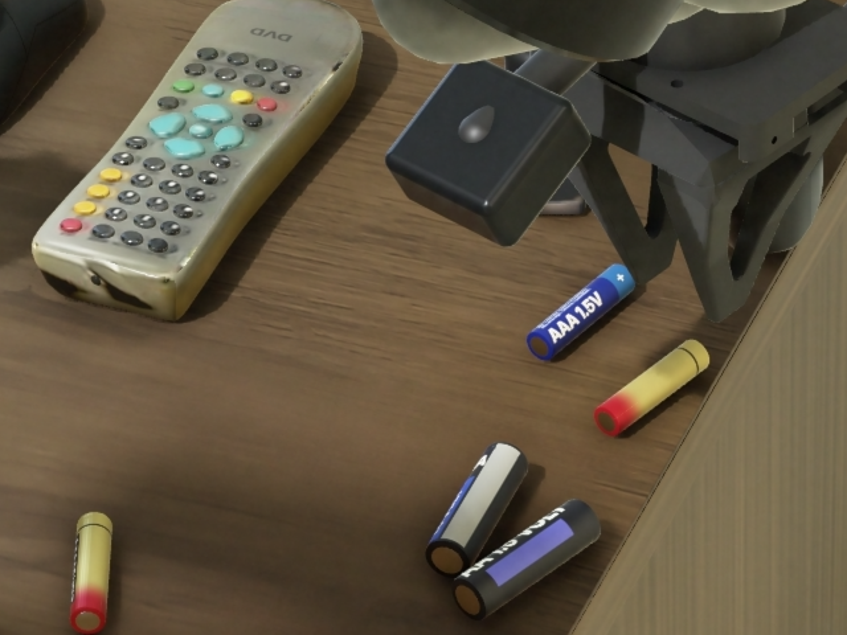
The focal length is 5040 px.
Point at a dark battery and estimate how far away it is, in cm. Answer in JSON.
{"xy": [535, 560], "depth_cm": 145.8}
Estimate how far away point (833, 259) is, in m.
1.699
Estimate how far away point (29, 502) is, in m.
1.502
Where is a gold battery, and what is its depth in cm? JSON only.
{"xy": [646, 386], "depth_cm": 152.6}
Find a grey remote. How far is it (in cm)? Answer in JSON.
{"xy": [102, 241], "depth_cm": 156.6}
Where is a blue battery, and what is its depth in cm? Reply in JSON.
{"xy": [579, 319], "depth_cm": 155.6}
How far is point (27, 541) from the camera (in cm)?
148.7
